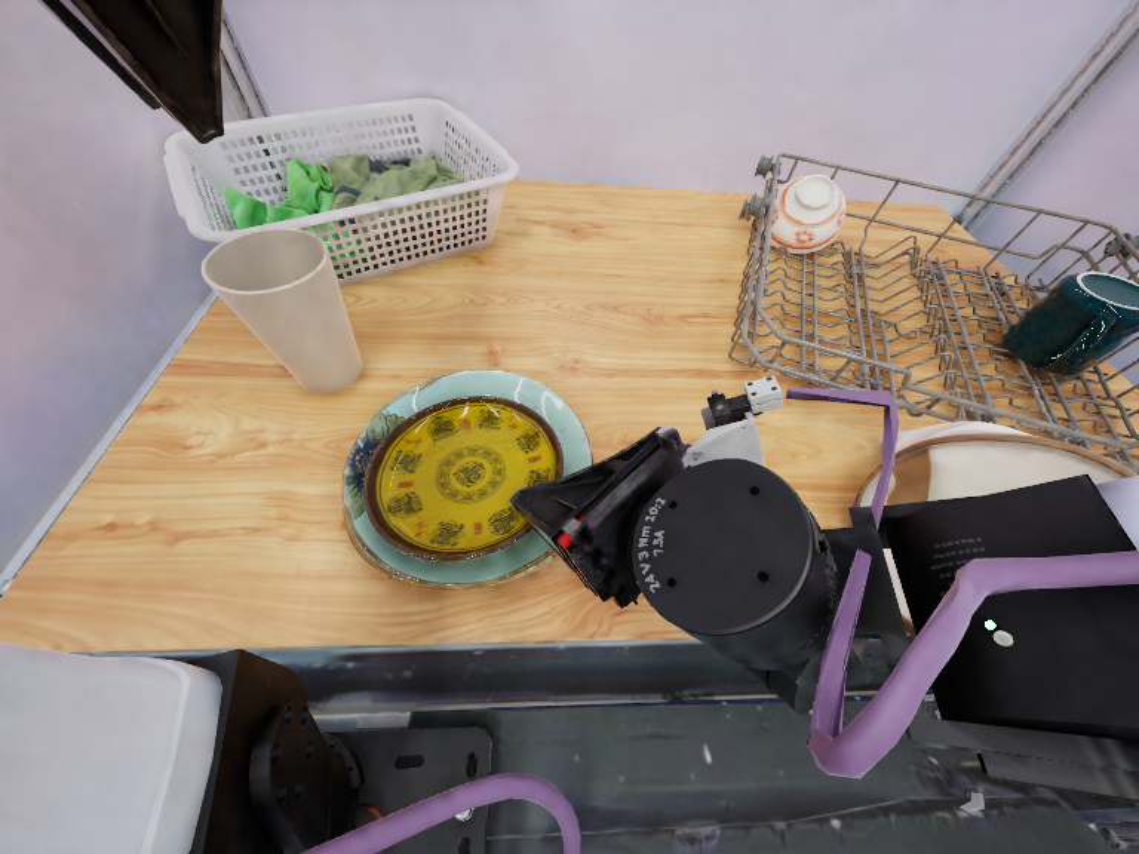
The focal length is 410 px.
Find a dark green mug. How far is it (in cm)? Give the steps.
Location: (1095, 332)
Endpoints: (1050, 292), (1107, 355)
Size in pixels = sqrt((1107 - 1050)^2 + (355 - 292)^2) = 85 px
Physical size ≈ 9.0 cm
Distance = focal length * physical size / size in pixels = 410 * 9.0 / 85 = 43.4 cm
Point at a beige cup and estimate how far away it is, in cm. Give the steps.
Location: (306, 332)
Endpoints: (258, 338), (333, 269)
Size in pixels = sqrt((333 - 258)^2 + (338 - 269)^2) = 102 px
Physical size ≈ 8.5 cm
Distance = focal length * physical size / size in pixels = 410 * 8.5 / 102 = 34.2 cm
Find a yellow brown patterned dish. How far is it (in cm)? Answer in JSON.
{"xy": [450, 495], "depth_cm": 31.8}
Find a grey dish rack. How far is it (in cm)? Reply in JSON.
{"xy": [758, 206], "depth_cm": 53.0}
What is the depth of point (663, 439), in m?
0.240
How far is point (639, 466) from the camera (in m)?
0.240
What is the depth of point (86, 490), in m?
0.337
